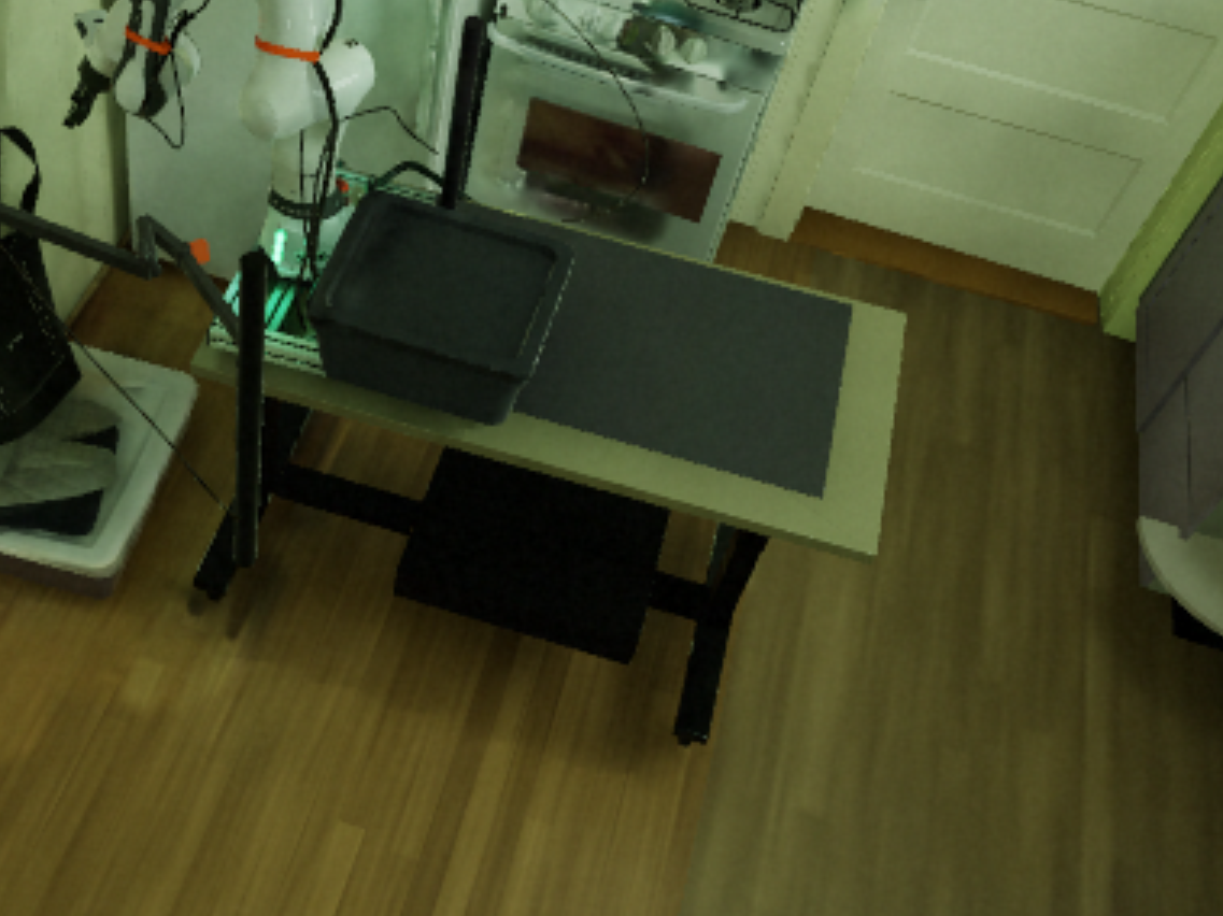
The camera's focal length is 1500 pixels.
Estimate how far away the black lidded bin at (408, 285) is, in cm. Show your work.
Real size ≈ 38.7 cm
Edges: (332, 252), (551, 316)
Size in pixels = √((551 − 332)² + (316 − 252)²) = 228 px
Distance = focal length × real size / size in pixels = 1500 × 38.7 / 228 = 254.6 cm
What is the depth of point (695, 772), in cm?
304.1
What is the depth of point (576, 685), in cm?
313.9
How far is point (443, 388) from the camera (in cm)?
249.6
